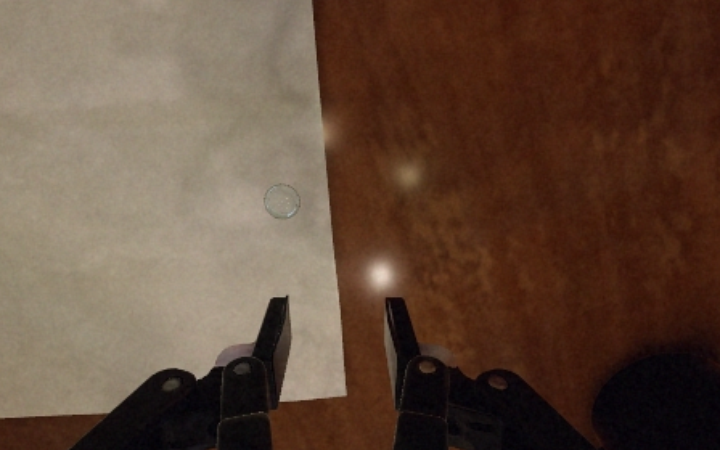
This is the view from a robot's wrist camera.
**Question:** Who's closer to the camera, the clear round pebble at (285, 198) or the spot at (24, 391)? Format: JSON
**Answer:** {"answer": "clear round pebble at (285, 198)"}

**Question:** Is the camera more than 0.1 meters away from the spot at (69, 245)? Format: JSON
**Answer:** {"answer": true}

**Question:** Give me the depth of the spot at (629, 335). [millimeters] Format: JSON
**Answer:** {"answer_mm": 234}

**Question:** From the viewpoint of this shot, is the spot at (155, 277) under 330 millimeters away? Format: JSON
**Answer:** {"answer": true}

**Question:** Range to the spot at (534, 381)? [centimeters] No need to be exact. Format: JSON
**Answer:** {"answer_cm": 24}

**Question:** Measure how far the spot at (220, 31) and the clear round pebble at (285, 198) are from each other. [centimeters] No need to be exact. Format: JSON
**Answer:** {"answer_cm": 8}

